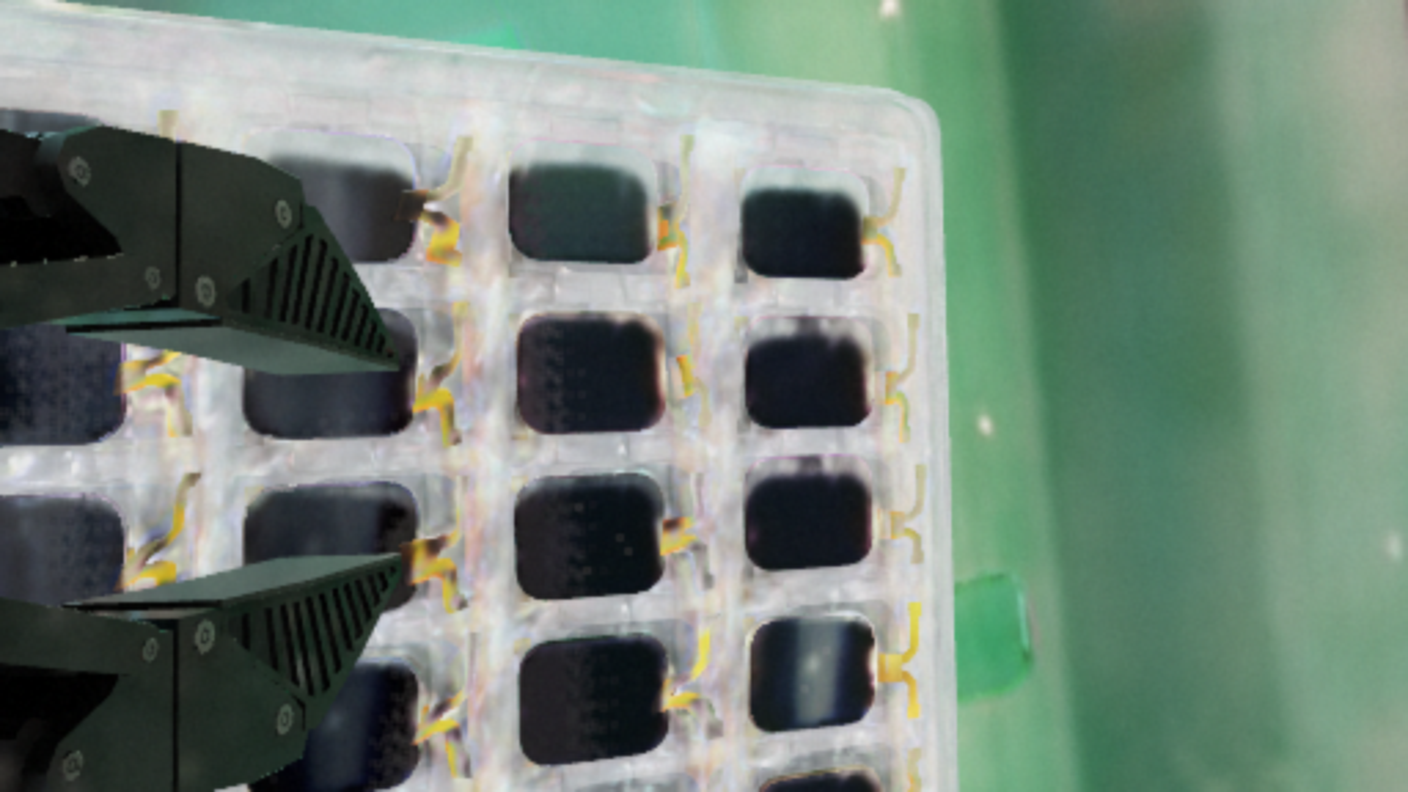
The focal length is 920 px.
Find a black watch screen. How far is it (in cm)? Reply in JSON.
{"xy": [790, 691], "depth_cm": 29.1}
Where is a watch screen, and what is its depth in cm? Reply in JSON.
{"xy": [559, 562], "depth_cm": 27.0}
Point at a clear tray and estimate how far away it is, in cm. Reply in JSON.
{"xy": [328, 89], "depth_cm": 25.2}
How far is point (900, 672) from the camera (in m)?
0.302
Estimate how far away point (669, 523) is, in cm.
28.0
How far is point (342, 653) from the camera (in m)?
0.170
